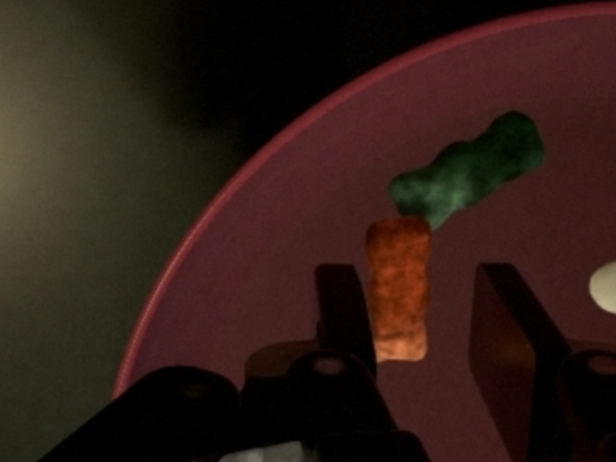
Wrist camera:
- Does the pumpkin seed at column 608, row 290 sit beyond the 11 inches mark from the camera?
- no
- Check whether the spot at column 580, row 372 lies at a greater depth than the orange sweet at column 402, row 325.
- no
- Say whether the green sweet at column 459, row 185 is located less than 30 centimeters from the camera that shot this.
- yes
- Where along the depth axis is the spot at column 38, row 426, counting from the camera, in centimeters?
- It's roughly 18.8 centimeters from the lens.
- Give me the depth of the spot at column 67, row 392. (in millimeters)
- Its depth is about 187 millimeters.
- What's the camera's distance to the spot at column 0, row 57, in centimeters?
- That's 16.8 centimeters.
